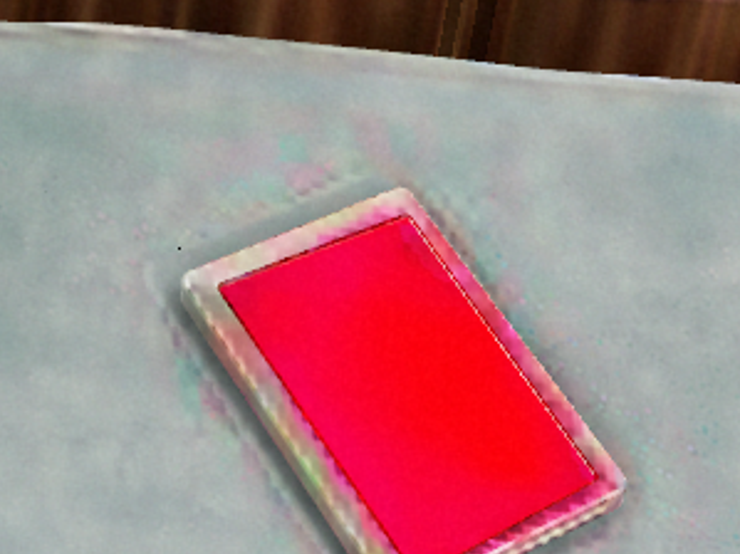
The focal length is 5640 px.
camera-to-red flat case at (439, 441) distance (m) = 1.72
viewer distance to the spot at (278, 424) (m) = 1.71
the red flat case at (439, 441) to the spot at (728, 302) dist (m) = 0.11
